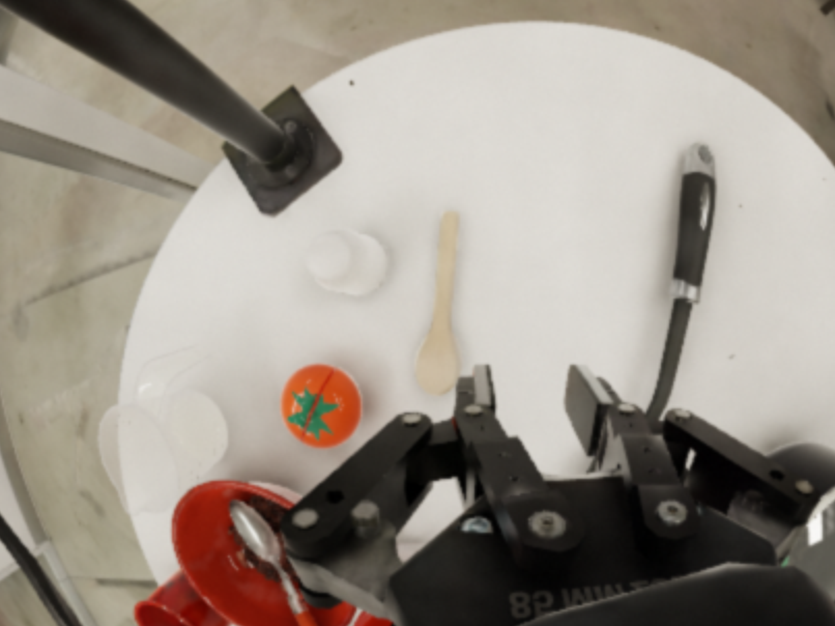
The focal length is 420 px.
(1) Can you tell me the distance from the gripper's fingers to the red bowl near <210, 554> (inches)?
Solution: 13 inches
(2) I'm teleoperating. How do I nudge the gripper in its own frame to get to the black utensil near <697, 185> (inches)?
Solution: right 6 inches, up 4 inches and forward 5 inches
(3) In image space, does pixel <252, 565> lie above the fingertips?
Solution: no
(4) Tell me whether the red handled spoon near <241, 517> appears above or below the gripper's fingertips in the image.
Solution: below
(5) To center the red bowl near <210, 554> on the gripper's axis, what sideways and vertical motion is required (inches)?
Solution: left 10 inches and down 8 inches
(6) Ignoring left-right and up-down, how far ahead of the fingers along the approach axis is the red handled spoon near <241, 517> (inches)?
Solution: 3 inches
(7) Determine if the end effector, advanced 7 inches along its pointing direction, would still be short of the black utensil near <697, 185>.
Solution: no
